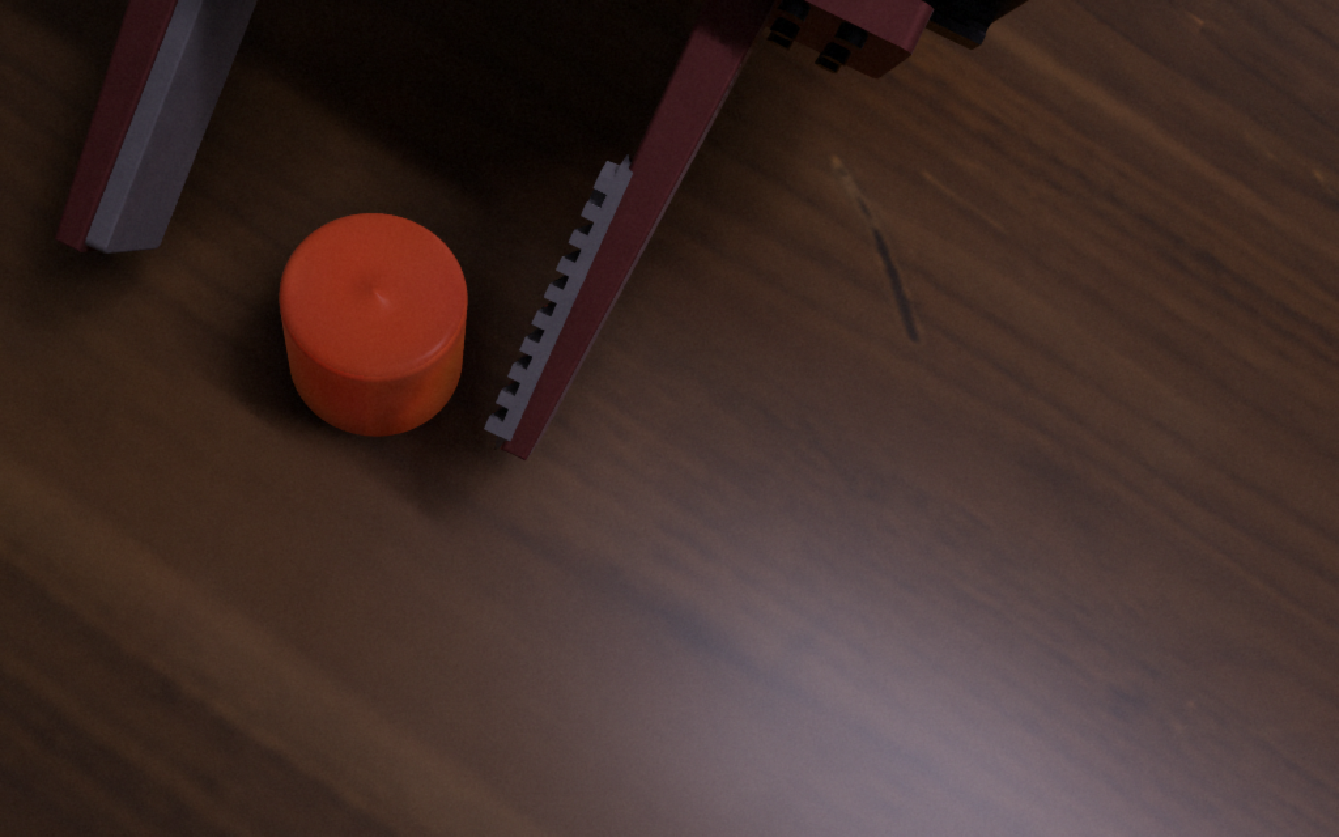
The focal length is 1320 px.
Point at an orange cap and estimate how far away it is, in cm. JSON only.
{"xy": [395, 336], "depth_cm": 18.8}
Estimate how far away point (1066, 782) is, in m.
0.211
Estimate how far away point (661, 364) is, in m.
0.221
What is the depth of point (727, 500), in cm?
21.6
